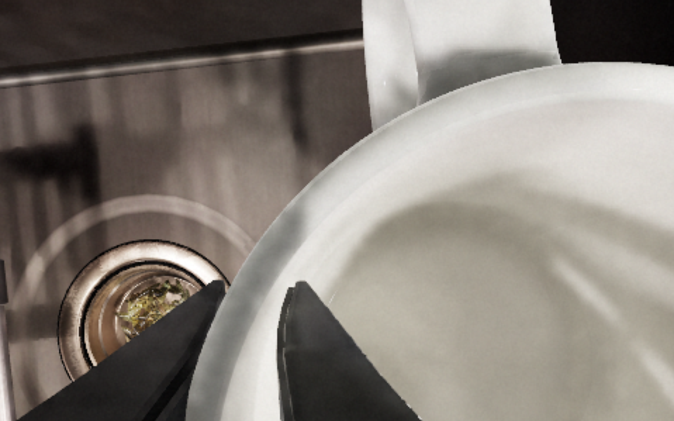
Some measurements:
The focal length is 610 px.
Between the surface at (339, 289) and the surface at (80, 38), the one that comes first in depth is the surface at (339, 289).
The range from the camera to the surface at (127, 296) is 41 cm.
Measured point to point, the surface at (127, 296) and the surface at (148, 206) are 7 cm apart.
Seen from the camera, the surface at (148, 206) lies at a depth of 37 cm.
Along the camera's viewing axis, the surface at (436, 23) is 7 cm out.
